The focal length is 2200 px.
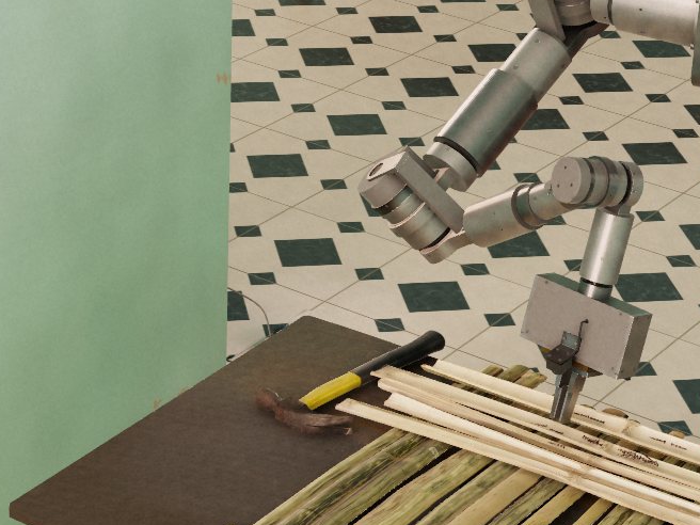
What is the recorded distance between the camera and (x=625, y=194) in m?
2.666

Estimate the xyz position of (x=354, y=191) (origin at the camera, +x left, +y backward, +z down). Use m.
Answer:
(-0.010, -4.692, -0.151)

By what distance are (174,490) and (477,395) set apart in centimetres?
43.0

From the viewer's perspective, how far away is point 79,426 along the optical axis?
3.262m

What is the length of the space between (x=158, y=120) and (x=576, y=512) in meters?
0.925

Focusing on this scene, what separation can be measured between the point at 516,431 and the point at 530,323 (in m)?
0.139

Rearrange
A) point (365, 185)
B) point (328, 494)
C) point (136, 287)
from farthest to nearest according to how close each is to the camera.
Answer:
point (136, 287)
point (365, 185)
point (328, 494)

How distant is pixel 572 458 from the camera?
272.7 centimetres

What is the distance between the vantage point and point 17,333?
307.7 cm

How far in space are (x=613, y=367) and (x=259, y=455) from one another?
1.489 ft

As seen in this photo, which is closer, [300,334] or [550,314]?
[550,314]

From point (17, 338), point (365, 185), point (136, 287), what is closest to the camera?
point (365, 185)

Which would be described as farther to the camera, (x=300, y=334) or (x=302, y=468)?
(x=300, y=334)

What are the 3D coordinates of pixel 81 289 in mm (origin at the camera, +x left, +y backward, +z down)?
(386, -3170, 39)

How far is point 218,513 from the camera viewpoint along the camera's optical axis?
8.641ft

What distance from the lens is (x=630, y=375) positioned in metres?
2.704

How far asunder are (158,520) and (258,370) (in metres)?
0.385

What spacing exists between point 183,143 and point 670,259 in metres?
1.495

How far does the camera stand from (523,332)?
9.072 feet

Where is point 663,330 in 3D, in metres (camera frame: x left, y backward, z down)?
(-0.594, -4.181, 0.129)

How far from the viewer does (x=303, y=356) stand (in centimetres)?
299.0

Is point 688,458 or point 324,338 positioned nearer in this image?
point 688,458

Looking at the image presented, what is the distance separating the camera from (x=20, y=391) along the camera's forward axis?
312.1 centimetres
